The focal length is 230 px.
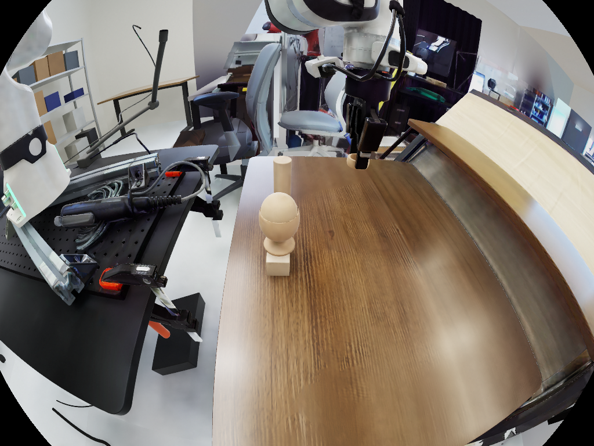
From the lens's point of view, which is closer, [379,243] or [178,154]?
[379,243]

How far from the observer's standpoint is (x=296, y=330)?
0.786ft

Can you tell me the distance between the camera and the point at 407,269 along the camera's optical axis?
309 mm

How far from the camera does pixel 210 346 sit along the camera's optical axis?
822mm

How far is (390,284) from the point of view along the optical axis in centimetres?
29.0

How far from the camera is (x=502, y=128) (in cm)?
36.7

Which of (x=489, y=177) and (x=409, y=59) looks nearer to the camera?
(x=409, y=59)

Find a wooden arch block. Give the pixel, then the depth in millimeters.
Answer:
[274, 263], 278 millimeters

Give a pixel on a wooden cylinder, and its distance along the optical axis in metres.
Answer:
(285, 171), 0.351 metres

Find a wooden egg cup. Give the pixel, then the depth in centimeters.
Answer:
(274, 236), 25.4 centimeters

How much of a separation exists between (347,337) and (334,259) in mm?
116

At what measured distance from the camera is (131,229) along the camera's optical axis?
29.4 centimetres

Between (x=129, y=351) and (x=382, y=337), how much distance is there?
0.29 meters

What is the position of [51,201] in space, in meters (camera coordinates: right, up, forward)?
(-0.455, 0.040, 0.244)

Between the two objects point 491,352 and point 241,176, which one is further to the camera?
point 241,176

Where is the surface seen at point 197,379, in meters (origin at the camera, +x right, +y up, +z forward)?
(-0.398, -0.626, 0.705)

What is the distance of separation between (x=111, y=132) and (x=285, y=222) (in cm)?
72.3

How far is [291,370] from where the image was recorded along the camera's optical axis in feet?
0.67

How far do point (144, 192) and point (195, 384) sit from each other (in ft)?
2.57

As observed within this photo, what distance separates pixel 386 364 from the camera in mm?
207
